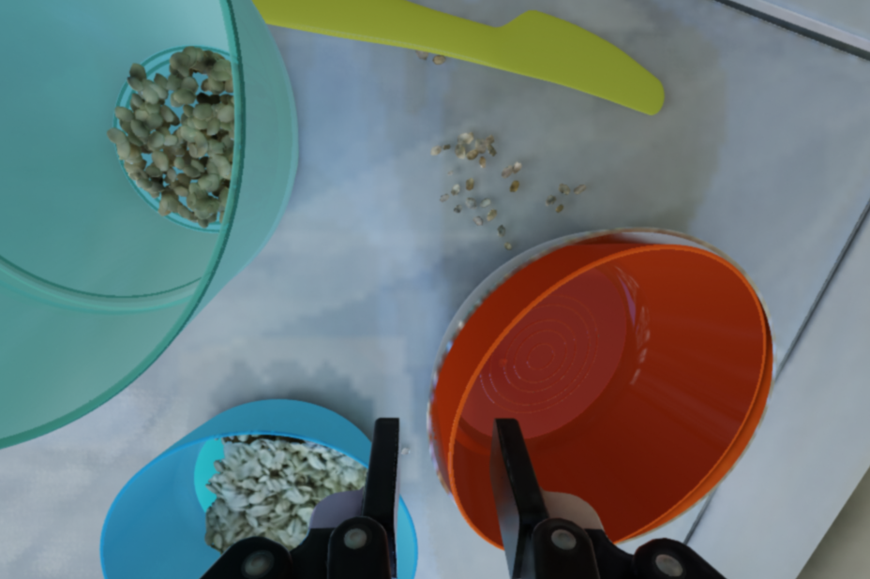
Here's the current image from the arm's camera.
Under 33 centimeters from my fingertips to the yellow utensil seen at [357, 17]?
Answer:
yes
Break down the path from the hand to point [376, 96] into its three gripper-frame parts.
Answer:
2.3 centimeters to the left, then 9.1 centimeters up, then 8.8 centimeters forward
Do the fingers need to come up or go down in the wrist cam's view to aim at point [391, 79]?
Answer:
up
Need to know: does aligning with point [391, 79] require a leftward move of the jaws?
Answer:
yes
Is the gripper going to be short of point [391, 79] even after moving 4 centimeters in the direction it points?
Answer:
yes
